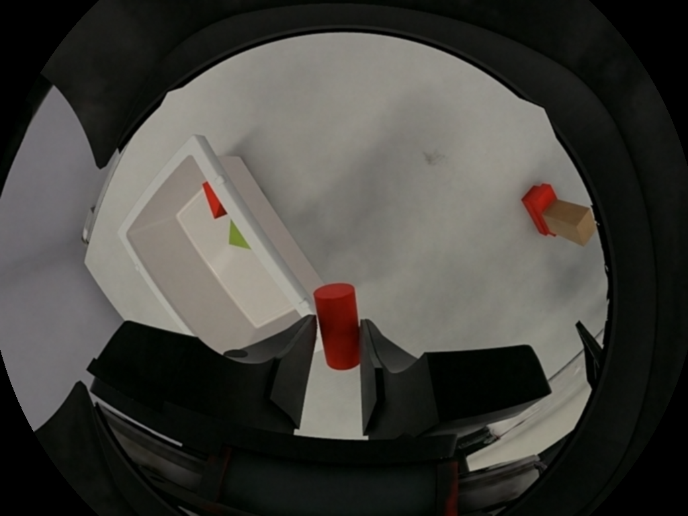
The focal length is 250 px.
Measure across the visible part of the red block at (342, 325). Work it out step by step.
Real size ~ 2.4 cm
Endpoints: (319, 330), (358, 323)
Size in the image = sqrt((358 - 319)**2 + (330 - 323)**2) = 40 px
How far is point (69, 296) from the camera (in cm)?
23.3
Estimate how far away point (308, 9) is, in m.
0.011
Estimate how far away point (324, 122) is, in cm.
19.3
